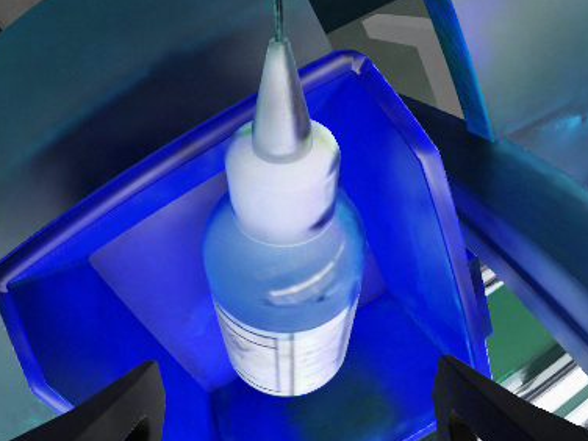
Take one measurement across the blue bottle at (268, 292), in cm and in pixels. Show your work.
Real size ≈ 4.9 cm
Endpoints: (211, 293), (359, 291)
Size in the image = √((359 - 211)² + (293 - 291)²) = 148 px
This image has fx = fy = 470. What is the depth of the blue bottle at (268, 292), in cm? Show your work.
Depth = focal length · real size / size in the image = 470 · 4.9 / 148 = 15.6 cm
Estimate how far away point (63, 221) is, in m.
0.131
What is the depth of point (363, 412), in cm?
21.7
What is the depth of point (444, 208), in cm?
13.9
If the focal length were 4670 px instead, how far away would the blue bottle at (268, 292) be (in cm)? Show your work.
Depth = focal length · real size / size in the image = 4670 · 4.9 / 148 = 154.6 cm
